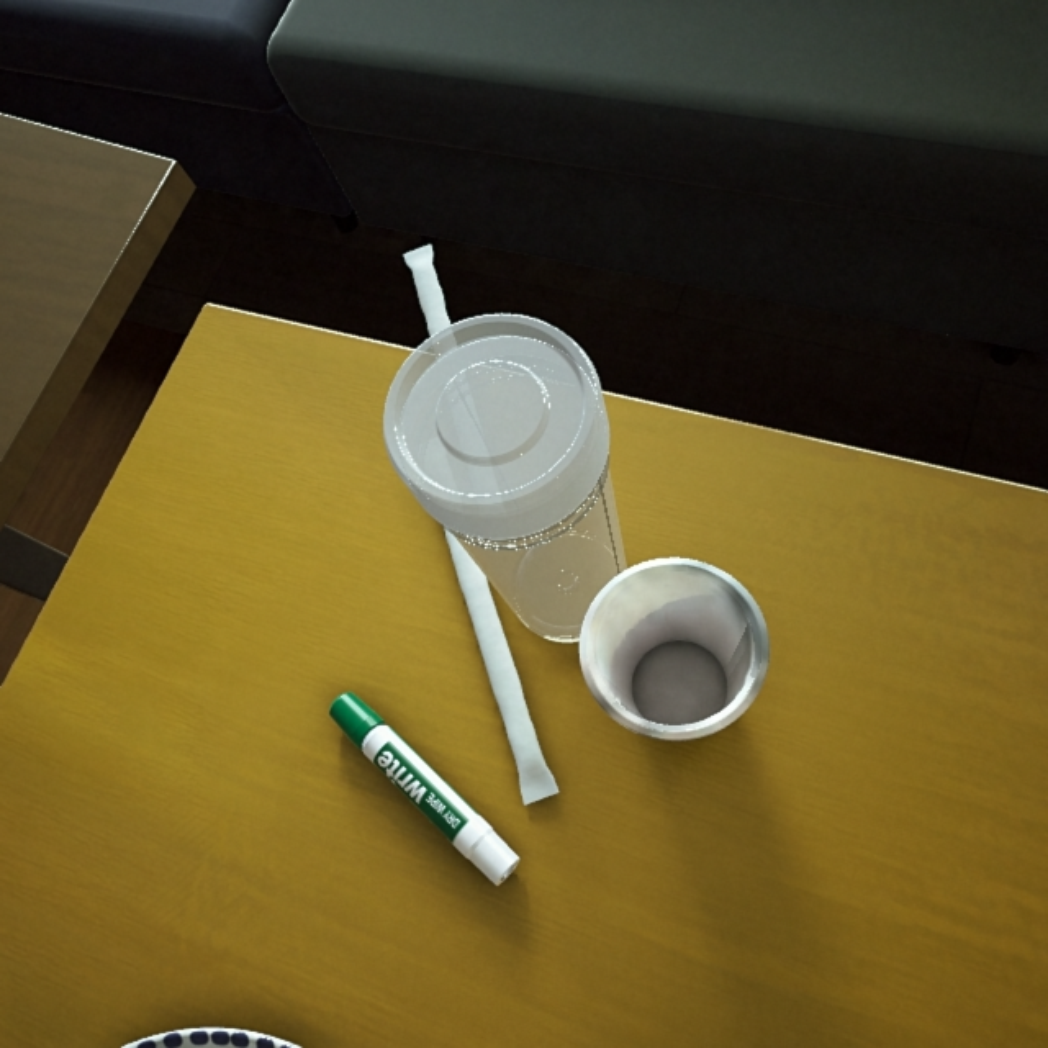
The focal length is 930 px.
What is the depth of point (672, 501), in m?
0.50
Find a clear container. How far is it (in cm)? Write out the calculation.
Position in the image: (510, 487)
Opposite edges: (452, 533), (603, 403)
Span in the image = sqrt((603 - 452)^2 + (533 - 403)^2) = 199 px
Physical span ≈ 7.0 cm
Distance from the camera = focal length * physical span / span in the image = 930 * 7.0 / 199 = 32.7 cm
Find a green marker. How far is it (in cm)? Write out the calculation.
Position in the image: (496, 865)
Opposite edges: (334, 699), (509, 874)
Span in the image = sqrt((509 - 334)^2 + (874 - 699)^2) = 247 px
Physical span ≈ 12.5 cm
Distance from the camera = focal length * physical span / span in the image = 930 * 12.5 / 247 = 47.1 cm
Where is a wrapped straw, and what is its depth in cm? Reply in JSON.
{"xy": [523, 736], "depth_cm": 46.4}
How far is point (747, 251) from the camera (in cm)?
117.8
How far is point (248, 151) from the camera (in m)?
1.37
